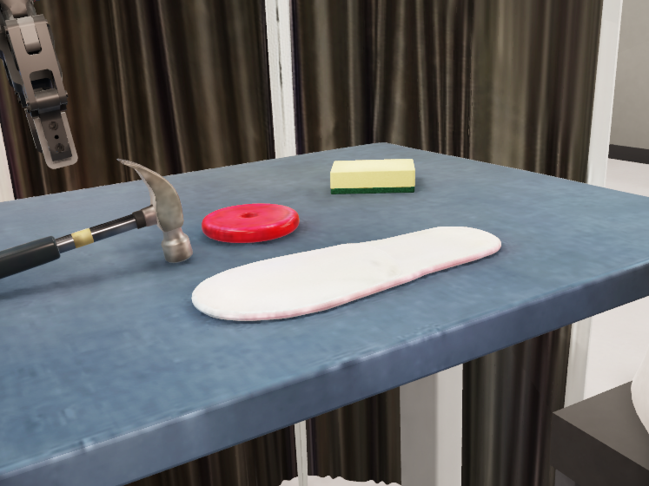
depth check: the surface at 259,325 vs the yellow sponge at pixel 353,177, which is farther
Answer:
the yellow sponge at pixel 353,177
From the camera's point of view, which is nearer: the white shoe insole at pixel 303,280 or the red round disc at pixel 256,226?
Answer:
the white shoe insole
From where this photo was taken, how far away is the surface at 557,248?
Answer:
0.573 meters
Compute the depth difference, the surface at 492,198 minus the surface at 124,455.
Answer:
0.395 meters
Which is closer to where the photo was taken from, the surface at 475,293 or the surface at 112,192?
Answer:
the surface at 475,293
